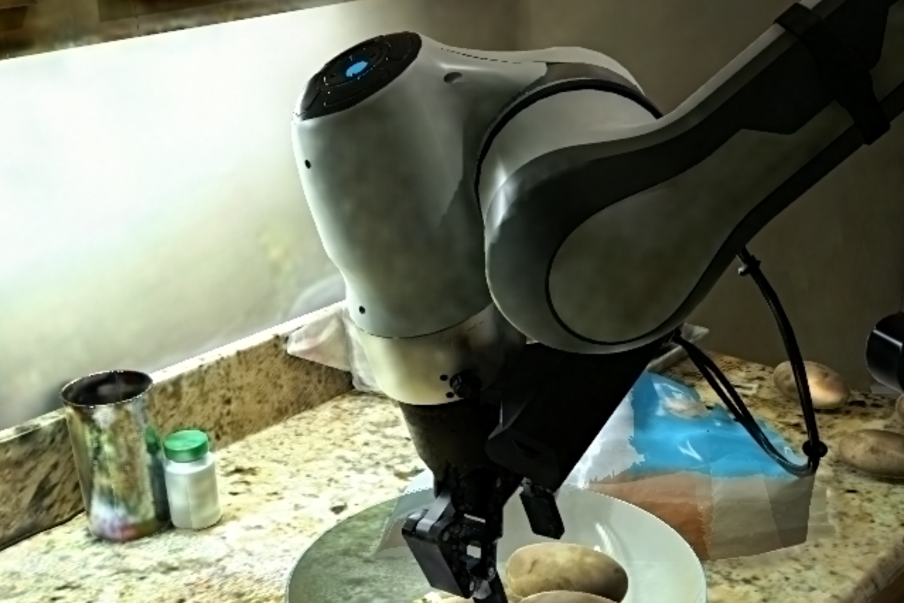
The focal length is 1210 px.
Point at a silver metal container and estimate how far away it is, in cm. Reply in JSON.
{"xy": [111, 408], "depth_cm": 107.0}
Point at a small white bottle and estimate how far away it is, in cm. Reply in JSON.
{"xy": [200, 506], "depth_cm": 112.9}
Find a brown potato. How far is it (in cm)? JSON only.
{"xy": [900, 460], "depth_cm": 113.3}
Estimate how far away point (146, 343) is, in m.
1.217
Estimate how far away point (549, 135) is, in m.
0.531
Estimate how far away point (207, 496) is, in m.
1.130
